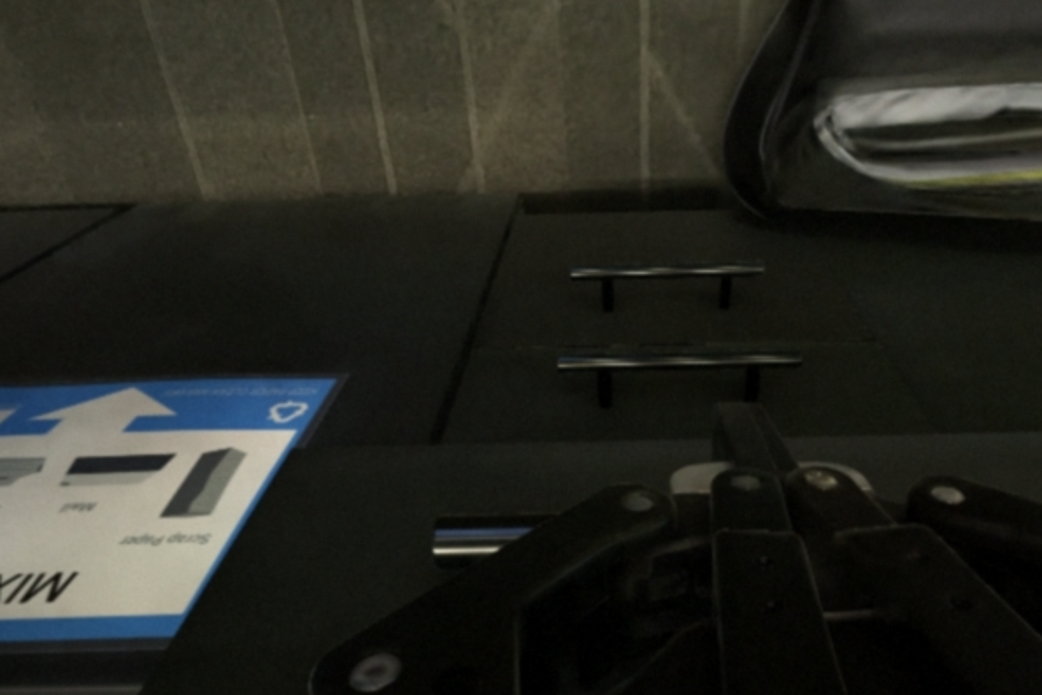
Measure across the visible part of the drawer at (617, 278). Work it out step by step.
Real size ≈ 30.3 cm
Edge pixels: (493, 281), (832, 275)
Size in the image = √((832 - 493)² + (281 - 275)²) = 339 px
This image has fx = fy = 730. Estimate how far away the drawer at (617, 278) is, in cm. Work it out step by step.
Distance from the camera = focal length × real size / size in the image = 730 × 30.3 / 339 = 65.2 cm
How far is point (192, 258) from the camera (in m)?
0.722
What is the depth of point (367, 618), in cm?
18.4
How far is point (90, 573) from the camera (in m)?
0.360
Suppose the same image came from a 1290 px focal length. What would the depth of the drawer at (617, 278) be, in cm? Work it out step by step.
Distance from the camera = focal length × real size / size in the image = 1290 × 30.3 / 339 = 115.3 cm
